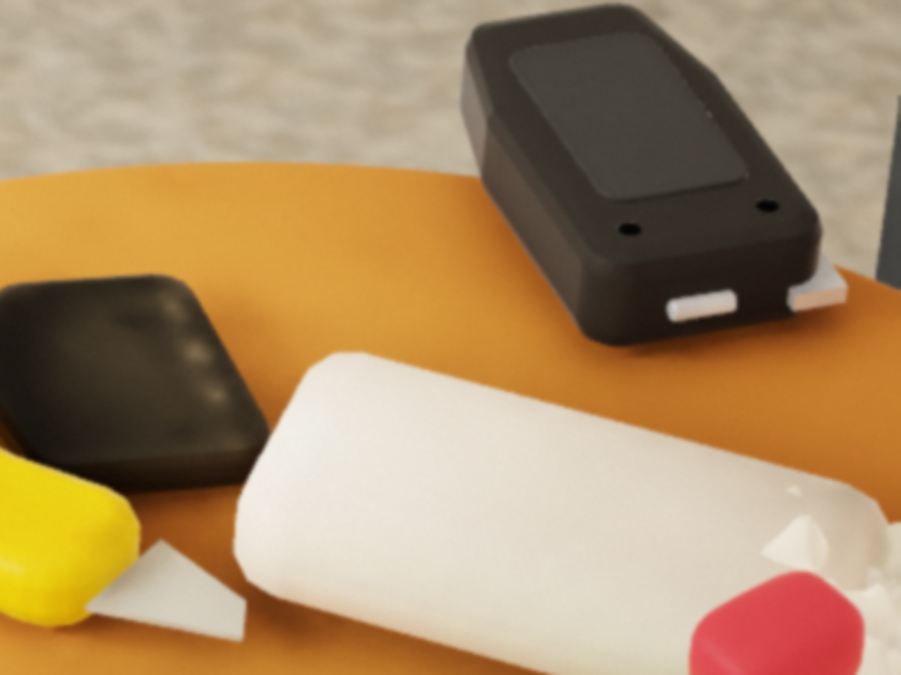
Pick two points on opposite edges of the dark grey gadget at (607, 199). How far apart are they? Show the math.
Physical size ~ 4.0 cm
Edge pixels: (527, 255), (740, 110)
Size in the image = sqrt((740 - 527)**2 + (255 - 110)**2) = 258 px
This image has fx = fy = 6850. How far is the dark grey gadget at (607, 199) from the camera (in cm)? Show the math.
Distance = focal length * physical size / size in the image = 6850 * 4.0 / 258 = 106.2 cm
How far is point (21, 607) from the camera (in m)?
0.95
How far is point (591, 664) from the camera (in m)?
0.94
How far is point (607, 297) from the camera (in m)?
1.00
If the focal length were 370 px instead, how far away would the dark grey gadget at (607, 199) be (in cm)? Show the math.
Distance = focal length * physical size / size in the image = 370 * 4.0 / 258 = 5.7 cm
